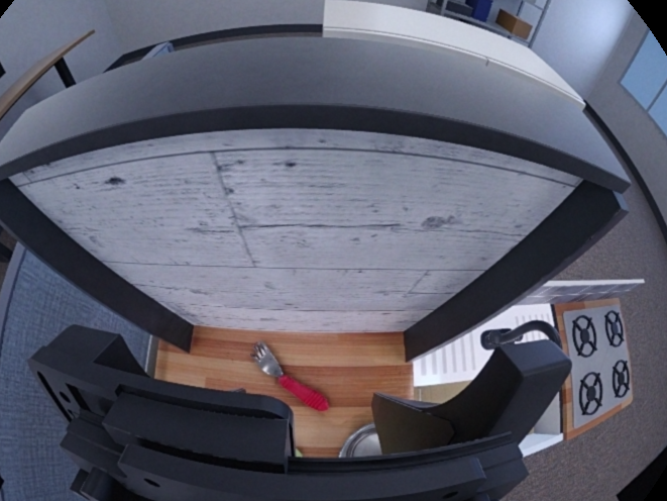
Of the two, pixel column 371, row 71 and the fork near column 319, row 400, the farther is the fork near column 319, row 400.
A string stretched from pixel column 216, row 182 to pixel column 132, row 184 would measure 4.4 cm.
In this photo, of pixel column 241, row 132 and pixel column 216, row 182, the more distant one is pixel column 216, row 182.
